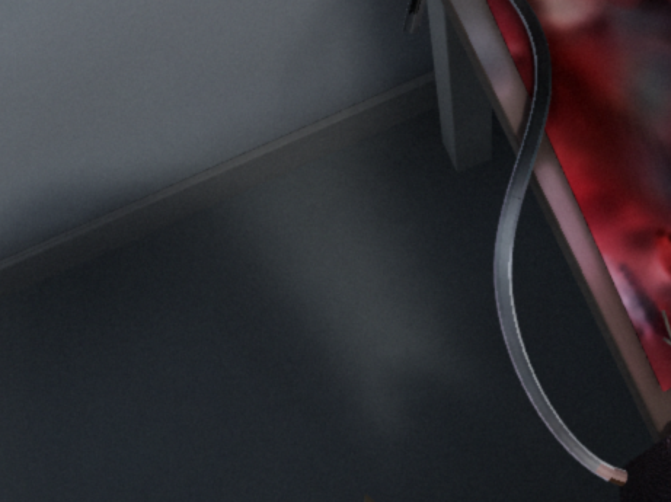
In this picture, how far from the camera is the spot at (427, 92), in inches?
Around 55.1 in

What is the Euclidean distance between the spot at (427, 92) and the spot at (629, 290), in inches?
Around 30.4 in

Would you say the spot at (219, 169) lies more than 100 in from where the camera is?
No

The spot at (644, 21) — depth, in inches?
Around 26.8 in

Estimate how far from the lens the spot at (670, 437) is. Measure in inches.
Around 24.9 in

What is the distance between the spot at (639, 239) and the spot at (670, 437), measured point to point, in inches?
Around 3.7 in

Depth of the spot at (639, 239) from the viewer, in inches?
Around 25.9 in

How far does the camera sit from the spot at (629, 290), in inches?
Around 25.7 in

